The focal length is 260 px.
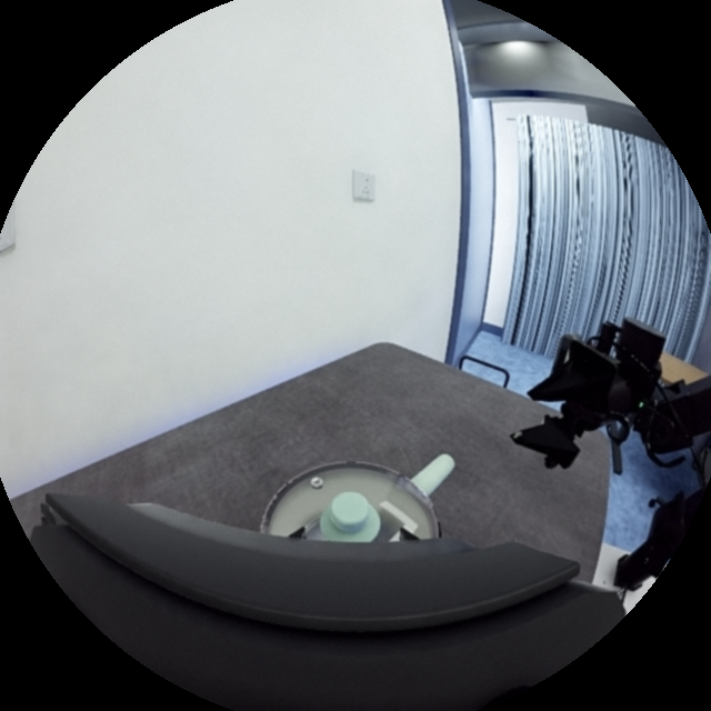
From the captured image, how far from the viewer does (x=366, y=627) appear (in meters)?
0.01

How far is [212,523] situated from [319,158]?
2.303ft

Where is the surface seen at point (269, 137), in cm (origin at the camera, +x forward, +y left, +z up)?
(40.2, 18.9, 47.8)

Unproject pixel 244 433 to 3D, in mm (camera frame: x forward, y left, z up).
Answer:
(486, 229, -162)

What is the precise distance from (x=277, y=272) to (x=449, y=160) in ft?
3.09

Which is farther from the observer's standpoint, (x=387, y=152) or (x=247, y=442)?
(x=387, y=152)

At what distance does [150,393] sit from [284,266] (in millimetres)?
419

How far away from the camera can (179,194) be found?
0.34 m

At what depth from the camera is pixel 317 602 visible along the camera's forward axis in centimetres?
1.3

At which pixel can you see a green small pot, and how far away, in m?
(439,468), 0.276 m

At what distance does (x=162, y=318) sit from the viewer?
40.5 cm

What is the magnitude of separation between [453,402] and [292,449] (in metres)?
0.38

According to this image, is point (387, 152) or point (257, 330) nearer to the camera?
point (257, 330)

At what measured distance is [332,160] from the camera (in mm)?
532

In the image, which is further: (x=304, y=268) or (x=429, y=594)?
(x=304, y=268)

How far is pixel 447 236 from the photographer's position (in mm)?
1017

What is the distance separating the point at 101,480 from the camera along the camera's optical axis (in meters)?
0.30

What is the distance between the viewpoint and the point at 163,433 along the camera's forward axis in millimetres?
455
